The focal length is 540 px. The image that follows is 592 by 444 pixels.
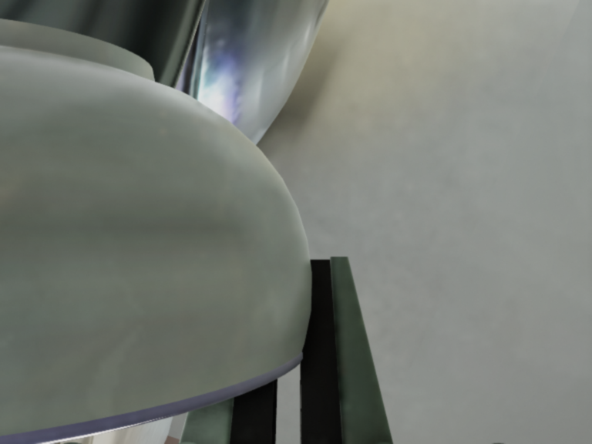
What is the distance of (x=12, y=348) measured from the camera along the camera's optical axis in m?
0.07

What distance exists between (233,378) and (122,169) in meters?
0.04

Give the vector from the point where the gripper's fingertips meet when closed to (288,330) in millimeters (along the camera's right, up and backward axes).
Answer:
(0, -2, 37)

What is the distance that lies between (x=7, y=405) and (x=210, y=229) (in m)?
0.04

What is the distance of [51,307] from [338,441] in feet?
0.19

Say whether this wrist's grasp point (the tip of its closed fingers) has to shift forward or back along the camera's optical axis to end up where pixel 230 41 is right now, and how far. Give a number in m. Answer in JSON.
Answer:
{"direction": "forward", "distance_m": 0.424}

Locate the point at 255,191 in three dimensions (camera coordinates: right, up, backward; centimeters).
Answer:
(-0.8, 0.6, -10.1)

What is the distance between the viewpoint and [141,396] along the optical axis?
7.6cm

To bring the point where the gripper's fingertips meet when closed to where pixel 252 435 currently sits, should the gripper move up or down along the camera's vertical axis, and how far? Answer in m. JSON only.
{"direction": "down", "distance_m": 0.020}

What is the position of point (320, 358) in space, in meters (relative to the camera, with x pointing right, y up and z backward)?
(0.005, -0.028, -0.113)

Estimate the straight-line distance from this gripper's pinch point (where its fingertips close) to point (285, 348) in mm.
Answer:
38

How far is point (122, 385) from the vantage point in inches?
2.91

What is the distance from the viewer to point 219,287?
3.36 inches

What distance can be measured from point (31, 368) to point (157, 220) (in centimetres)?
2.5

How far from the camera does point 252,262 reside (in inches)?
3.66

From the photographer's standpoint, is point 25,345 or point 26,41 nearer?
point 25,345

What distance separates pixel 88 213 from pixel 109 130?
16 millimetres

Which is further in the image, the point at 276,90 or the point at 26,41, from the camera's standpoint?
the point at 276,90

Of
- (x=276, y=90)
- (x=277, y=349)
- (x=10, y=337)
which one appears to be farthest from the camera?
(x=276, y=90)

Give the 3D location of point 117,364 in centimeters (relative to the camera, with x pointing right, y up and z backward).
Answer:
(-2.4, -1.9, -7.3)

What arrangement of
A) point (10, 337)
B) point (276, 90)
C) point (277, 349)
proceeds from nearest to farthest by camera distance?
point (10, 337), point (277, 349), point (276, 90)

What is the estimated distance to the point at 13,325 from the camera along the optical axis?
6.7 centimetres

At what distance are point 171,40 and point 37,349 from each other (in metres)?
0.41

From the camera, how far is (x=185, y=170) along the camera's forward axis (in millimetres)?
88

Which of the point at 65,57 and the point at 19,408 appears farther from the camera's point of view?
the point at 65,57

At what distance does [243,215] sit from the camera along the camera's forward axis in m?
0.09

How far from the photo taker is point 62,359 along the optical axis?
69 mm
